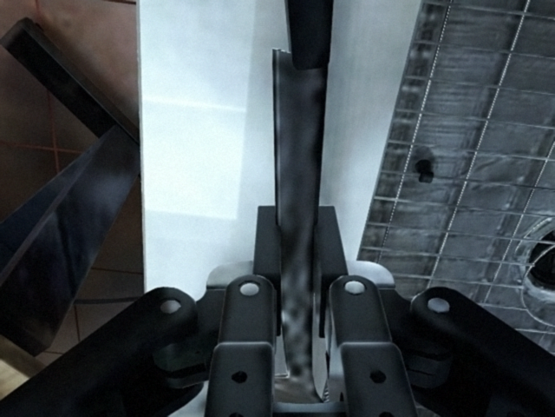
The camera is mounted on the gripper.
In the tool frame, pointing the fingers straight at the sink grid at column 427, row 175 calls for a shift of 120 mm right and 108 mm down.
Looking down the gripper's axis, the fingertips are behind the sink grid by 246 mm.
